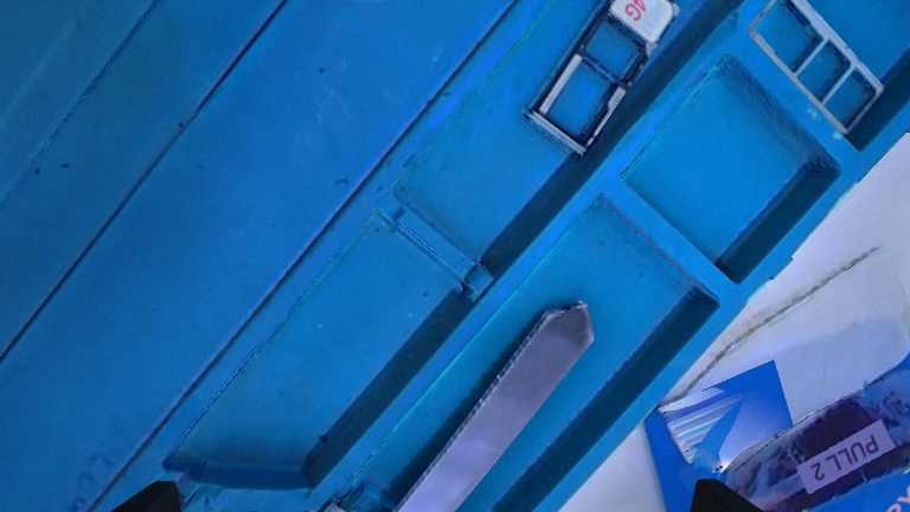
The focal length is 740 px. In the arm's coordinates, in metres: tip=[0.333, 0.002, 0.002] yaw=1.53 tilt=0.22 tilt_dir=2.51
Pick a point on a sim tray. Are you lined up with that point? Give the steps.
Sim tray: at (628, 16)
Spot straight below the gripper: (401, 346)
Gap right in the picture: about 0.048 m
Gap up in the picture: about 0.077 m
Picture right, in the arm's axes = (cos(yaw), sin(yaw)) = (cos(1.53), sin(1.53)) = (0.041, 0.999)
Picture up, in the arm's axes = (-sin(yaw), cos(yaw)) = (-0.999, 0.041)
Move = gap right * picture right + gap up * picture up = 0.048 * (0.041, 0.999) + 0.077 * (-0.999, 0.041) = (-0.075, 0.051) m
Goal = tip + move = (0.333, 0.002) + (-0.075, 0.051) = (0.258, 0.053) m
Distance to move = sqrt((-0.075)^2 + 0.051^2) = 0.091 m
Lined up (within 0.02 m)? 0.091 >= 0.02, so no
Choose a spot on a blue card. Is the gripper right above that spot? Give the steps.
Blue card: at (699, 442)
Spot straight below the gripper: (401, 346)
Gap right in the picture: about 0.078 m
Gap up in the picture: about -0.029 m
Picture right, in the arm's axes = (cos(yaw), sin(yaw)) = (cos(1.53), sin(1.53)) = (0.041, 0.999)
Picture up, in the arm's axes = (-sin(yaw), cos(yaw)) = (-0.999, 0.041)
Move = gap right * picture right + gap up * picture up = 0.078 * (0.041, 0.999) + (-0.029) * (-0.999, 0.041) = (0.032, 0.077) m
Goal = tip + move = (0.333, 0.002) + (0.032, 0.077) = (0.365, 0.079) m
Distance to move = sqrt(0.032^2 + 0.077^2) = 0.083 m
Lined up (within 0.02 m)? 0.083 >= 0.02, so no
